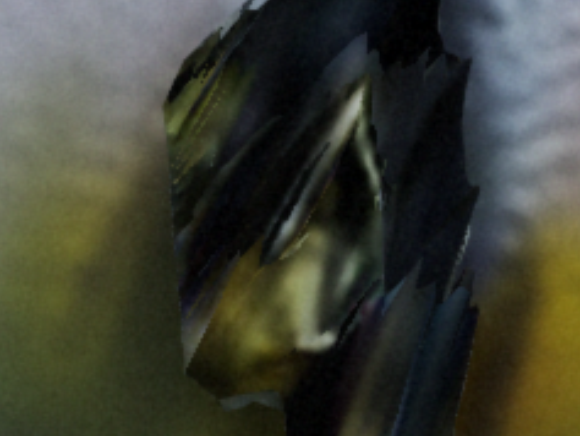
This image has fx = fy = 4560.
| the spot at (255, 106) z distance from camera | 74.4 centimetres |
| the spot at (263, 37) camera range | 74.6 centimetres |
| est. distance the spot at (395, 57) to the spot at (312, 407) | 6.3 centimetres |
